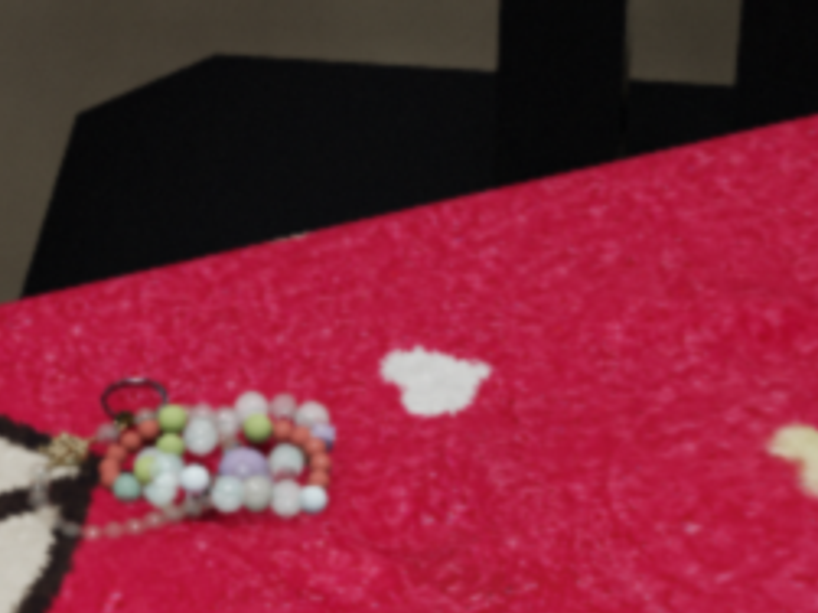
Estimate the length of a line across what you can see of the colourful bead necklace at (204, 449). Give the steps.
Real size ≈ 5.8 cm
Edges: (114, 444), (328, 456)
Size in pixels = √((328 − 114)² + (456 − 444)²) = 214 px
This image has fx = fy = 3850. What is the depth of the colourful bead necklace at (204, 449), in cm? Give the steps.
Distance = focal length × real size / size in pixels = 3850 × 5.8 / 214 = 104.3 cm
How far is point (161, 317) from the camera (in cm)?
108.6
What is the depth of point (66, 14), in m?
2.460
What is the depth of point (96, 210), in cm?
187.1
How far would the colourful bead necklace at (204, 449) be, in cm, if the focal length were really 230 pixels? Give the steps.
Distance = focal length × real size / size in pixels = 230 × 5.8 / 214 = 6.2 cm
